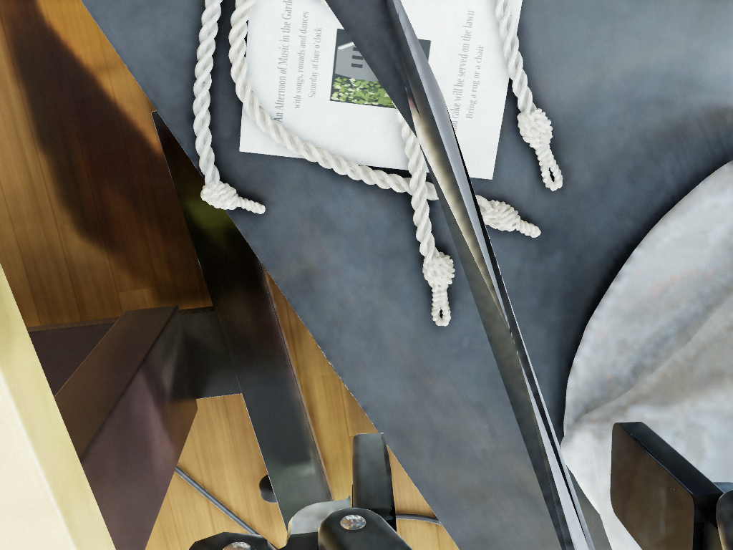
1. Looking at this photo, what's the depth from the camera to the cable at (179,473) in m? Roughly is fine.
1.06
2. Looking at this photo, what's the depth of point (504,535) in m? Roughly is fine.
0.59
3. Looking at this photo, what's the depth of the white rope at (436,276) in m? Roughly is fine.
0.50
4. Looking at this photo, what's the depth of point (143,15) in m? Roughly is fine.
0.46
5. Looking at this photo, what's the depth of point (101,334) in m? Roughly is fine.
0.91
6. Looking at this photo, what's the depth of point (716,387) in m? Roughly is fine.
0.36
